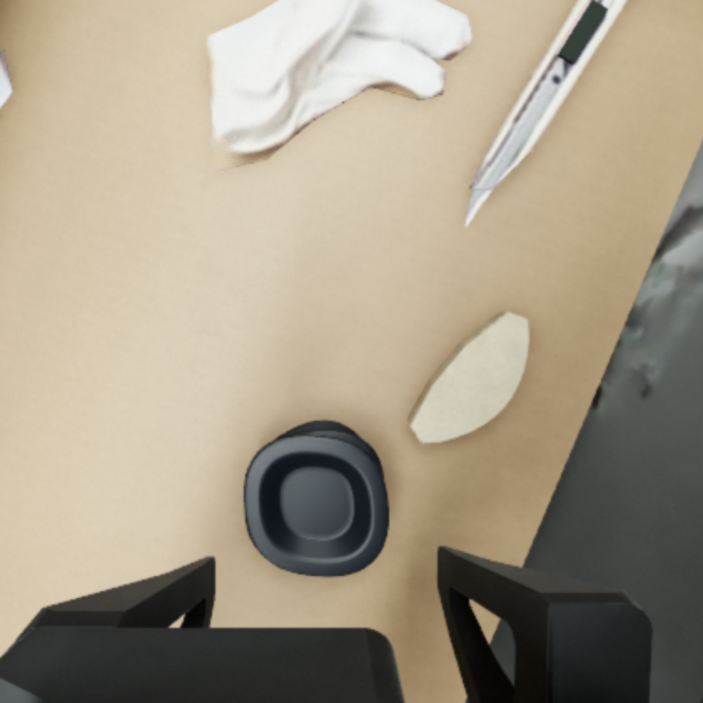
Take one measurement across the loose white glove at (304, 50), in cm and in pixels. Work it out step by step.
True span ~ 10.5 cm
Edges: (207, 87), (436, 1)
Span in the image = sqrt((436 - 207)**2 + (87 - 1)**2) = 245 px
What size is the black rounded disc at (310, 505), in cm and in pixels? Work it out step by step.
True span ~ 6.2 cm
Edges: (244, 505), (388, 505)
Span in the image = 388 - 244 = 144 px
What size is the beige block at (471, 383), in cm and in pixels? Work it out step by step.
True span ~ 6.9 cm
Edges: (417, 438), (529, 327)
Span in the image = sqrt((529 - 417)**2 + (438 - 327)**2) = 158 px
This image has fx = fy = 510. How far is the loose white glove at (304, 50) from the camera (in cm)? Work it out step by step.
Depth = focal length * true span / span in the image = 510 * 10.5 / 245 = 21.9 cm
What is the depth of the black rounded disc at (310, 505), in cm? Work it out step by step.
Depth = focal length * true span / span in the image = 510 * 6.2 / 144 = 22.0 cm
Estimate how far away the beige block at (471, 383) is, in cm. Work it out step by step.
Depth = focal length * true span / span in the image = 510 * 6.9 / 158 = 22.3 cm
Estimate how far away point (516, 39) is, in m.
0.225
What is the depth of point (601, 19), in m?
0.216
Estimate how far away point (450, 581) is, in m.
0.156
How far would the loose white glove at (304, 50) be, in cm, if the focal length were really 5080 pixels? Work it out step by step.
Depth = focal length * true span / span in the image = 5080 * 10.5 / 245 = 217.7 cm
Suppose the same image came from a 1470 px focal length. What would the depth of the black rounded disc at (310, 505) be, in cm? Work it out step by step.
Depth = focal length * true span / span in the image = 1470 * 6.2 / 144 = 63.3 cm
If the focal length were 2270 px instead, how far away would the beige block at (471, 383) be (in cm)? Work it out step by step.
Depth = focal length * true span / span in the image = 2270 * 6.9 / 158 = 99.1 cm
